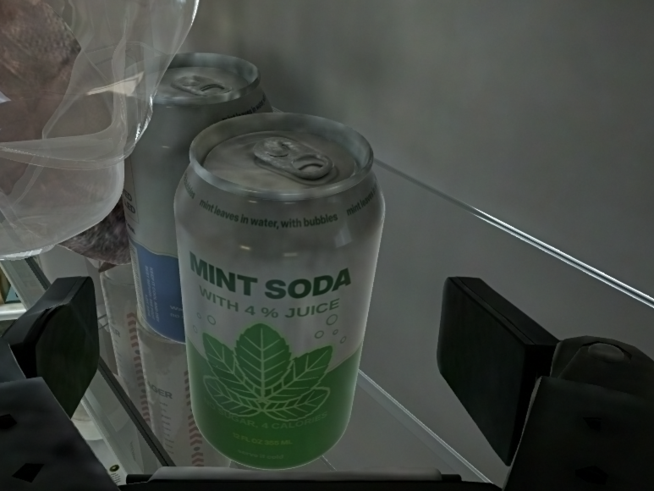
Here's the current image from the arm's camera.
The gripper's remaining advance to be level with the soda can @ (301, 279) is 0.026 m.
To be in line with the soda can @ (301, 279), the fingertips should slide 0.011 m to the right.
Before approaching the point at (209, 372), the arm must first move 0.017 m to the left and 0.041 m down.
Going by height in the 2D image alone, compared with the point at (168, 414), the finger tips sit higher.
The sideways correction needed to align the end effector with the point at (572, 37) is 0.078 m to the right.
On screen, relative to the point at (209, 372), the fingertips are higher.
